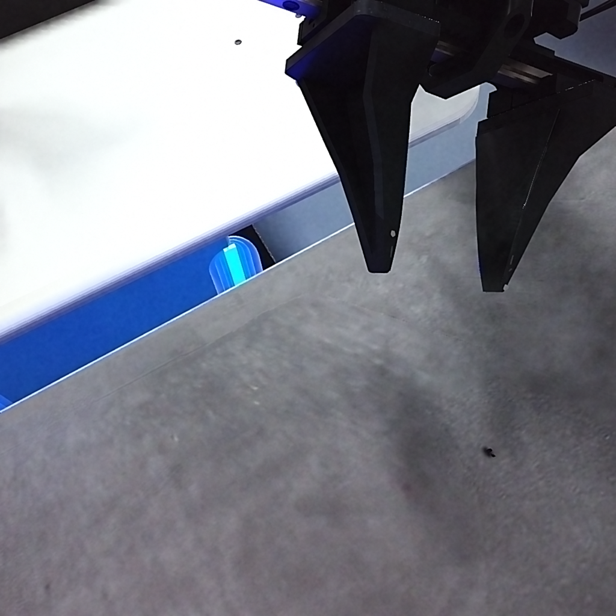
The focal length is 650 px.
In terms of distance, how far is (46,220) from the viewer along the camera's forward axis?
1.339 feet

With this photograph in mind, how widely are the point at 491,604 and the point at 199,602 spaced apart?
126 mm

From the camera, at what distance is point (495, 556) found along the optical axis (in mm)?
282

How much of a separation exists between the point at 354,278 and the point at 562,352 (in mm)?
115

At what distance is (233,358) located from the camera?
0.346 meters

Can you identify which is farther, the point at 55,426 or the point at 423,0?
the point at 55,426

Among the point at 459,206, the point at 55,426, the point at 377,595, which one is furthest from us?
the point at 459,206

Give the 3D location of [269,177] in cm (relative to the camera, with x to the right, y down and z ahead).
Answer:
(-2.4, -8.2, 40.6)

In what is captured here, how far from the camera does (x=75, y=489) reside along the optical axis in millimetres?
320

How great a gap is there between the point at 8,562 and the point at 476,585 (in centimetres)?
21.5

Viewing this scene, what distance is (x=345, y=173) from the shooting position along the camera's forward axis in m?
0.235

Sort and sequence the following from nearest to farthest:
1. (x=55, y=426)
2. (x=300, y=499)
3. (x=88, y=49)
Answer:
1. (x=300, y=499)
2. (x=55, y=426)
3. (x=88, y=49)

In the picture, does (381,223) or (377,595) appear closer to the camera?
(381,223)

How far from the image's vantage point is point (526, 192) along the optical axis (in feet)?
0.790

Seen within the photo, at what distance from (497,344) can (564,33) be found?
154mm

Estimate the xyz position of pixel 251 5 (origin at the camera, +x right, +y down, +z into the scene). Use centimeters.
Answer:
(-4.2, -22.8, 49.0)

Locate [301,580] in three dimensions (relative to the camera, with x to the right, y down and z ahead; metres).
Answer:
(-0.003, 0.120, 0.287)

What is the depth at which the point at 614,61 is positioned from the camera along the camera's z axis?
1.455m

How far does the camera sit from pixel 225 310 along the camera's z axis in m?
0.362

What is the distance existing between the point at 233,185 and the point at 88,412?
16.2 cm

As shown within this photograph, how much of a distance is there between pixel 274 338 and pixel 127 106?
0.706 ft

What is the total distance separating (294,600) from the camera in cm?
28.3

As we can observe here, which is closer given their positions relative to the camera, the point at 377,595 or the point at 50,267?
the point at 377,595
